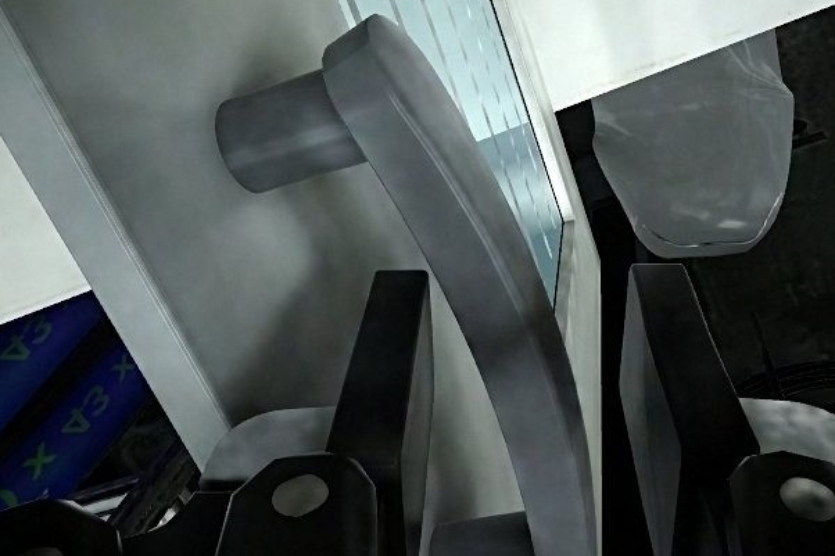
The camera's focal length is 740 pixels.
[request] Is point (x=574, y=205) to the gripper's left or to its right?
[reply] Right.
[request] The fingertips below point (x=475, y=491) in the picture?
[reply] No.
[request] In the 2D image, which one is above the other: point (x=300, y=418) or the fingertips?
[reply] The fingertips.
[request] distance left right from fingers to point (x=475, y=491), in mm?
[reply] 8 mm left.
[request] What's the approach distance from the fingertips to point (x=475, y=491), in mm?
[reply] 25 mm.
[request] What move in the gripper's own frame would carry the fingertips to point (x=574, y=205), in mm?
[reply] 40 mm right, then 98 mm down, then 273 mm forward.
